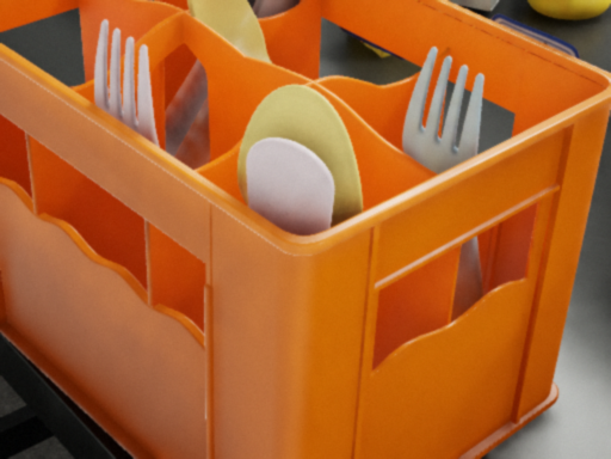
### Is the point at (170, 430) nearer the camera than the white pink fork at (116, 104), or is it the reverse?
The white pink fork at (116, 104) is nearer.

### How much more remote from the camera is the point at (604, 293) than the point at (565, 300)?
I'd say 8.8 centimeters.

### Does the point at (161, 430) or the point at (550, 26) sit farther from the camera?
It's the point at (550, 26).

### please estimate depth for the point at (322, 84)
The camera is 35.9 centimeters from the point at (322, 84).

### What's the depth of the point at (122, 297) in this frame?
I'd say 36.3 centimeters.

### how far is the point at (604, 293) from the white pink fork at (116, 104) in real life
Somewhere around 23.8 centimeters.

